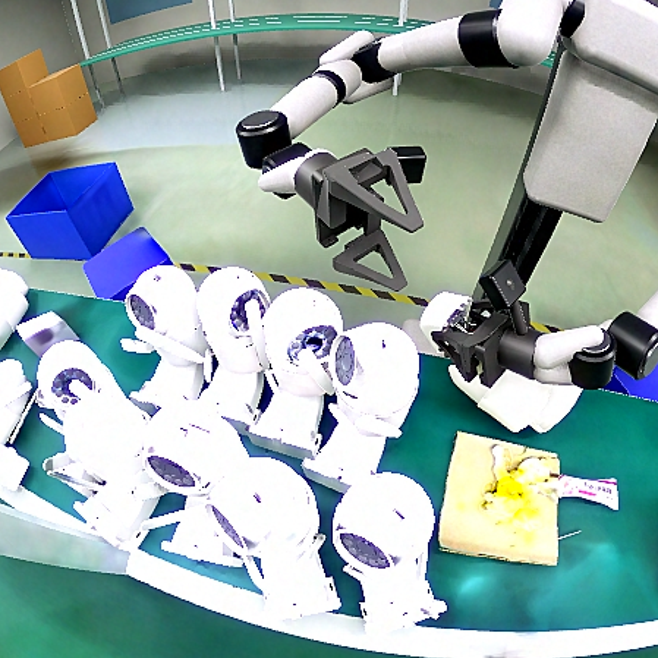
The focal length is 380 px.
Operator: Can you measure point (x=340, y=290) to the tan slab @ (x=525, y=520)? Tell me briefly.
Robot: Around 1371mm, point to point.
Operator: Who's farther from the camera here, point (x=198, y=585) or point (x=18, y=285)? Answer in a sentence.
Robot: Point (x=18, y=285) lies farther out.
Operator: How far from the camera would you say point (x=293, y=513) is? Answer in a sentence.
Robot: Its depth is about 293mm.
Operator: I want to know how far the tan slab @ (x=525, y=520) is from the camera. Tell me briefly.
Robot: Estimated at 416mm.
